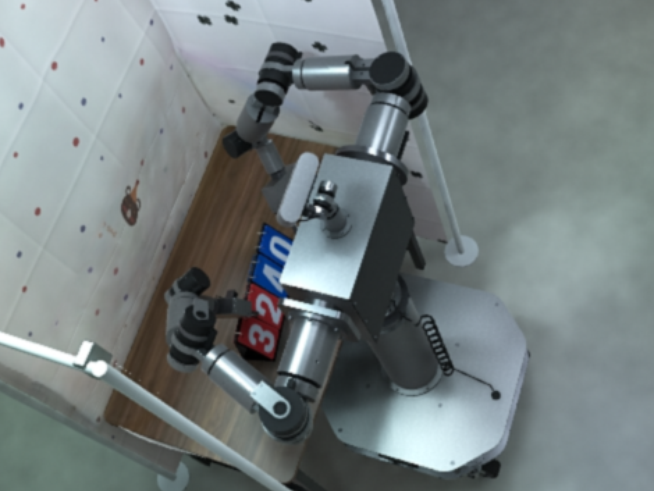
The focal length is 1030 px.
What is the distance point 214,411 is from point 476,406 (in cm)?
78.4

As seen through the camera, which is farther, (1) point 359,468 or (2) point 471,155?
(2) point 471,155

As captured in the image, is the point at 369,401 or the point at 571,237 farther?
the point at 571,237

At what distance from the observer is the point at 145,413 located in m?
2.896

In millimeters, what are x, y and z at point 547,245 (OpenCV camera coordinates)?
(765, 0, 3606)

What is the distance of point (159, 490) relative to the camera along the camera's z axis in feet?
11.740

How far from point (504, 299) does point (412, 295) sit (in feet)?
1.523

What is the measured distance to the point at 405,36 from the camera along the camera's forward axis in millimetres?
4080

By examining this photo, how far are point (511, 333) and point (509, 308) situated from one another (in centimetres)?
42.6

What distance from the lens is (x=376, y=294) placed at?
2.305 m

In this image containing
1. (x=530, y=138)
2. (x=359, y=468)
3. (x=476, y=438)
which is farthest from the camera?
(x=530, y=138)

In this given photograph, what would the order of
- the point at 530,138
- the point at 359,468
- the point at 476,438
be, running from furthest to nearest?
the point at 530,138 → the point at 359,468 → the point at 476,438

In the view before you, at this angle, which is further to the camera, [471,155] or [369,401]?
[471,155]

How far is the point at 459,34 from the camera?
4.027 m

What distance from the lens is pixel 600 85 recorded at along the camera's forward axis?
3800mm

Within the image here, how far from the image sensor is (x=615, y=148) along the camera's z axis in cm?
369.0

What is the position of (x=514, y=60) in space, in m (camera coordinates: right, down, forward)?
(0.710, -0.703, 3.925)

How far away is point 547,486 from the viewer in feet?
10.803

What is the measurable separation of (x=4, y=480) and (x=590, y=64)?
8.680 feet

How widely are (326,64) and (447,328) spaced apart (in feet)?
3.600

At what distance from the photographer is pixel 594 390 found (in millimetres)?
3376

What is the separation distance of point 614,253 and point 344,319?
168.8 centimetres

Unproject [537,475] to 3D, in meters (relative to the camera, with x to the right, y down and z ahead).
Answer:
(0.670, 0.731, 3.313)
